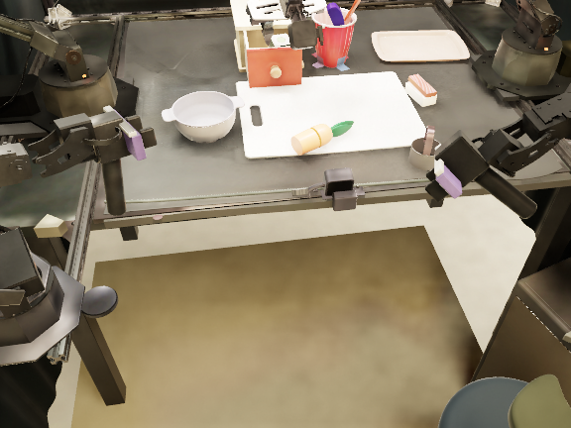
(1) Quick one: depth of the rectangular tray @ <438, 41>? No need to be exact.
Solution: 52 inches
(2) distance from camera to the bowl @ <201, 114>? No need to be exact.
Solution: 42 inches
(3) Quick one: depth of the point at <89, 384>? No need to be exact.
Solution: 58 inches
(4) Which of these is closer to the viewer: the point at <212, 207> or the point at <120, 286>?
Solution: The point at <212, 207>
(5) What distance separates the orange toy carrot @ <324, 136> from the camera? No need to be exact.
Solution: 38 inches
